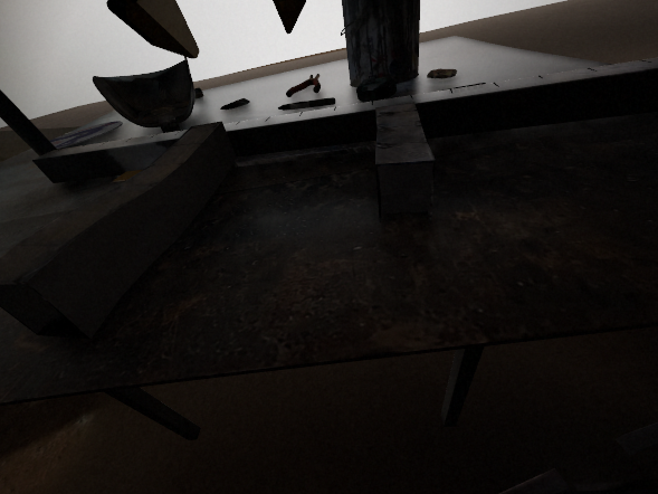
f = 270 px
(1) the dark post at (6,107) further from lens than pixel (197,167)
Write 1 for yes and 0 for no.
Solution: 1
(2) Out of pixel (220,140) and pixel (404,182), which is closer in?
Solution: pixel (404,182)
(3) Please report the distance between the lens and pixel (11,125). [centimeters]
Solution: 64.6 centimeters
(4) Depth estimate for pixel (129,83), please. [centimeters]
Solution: 86.9 centimeters
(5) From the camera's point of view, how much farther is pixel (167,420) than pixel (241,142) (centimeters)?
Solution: 50.3 centimeters
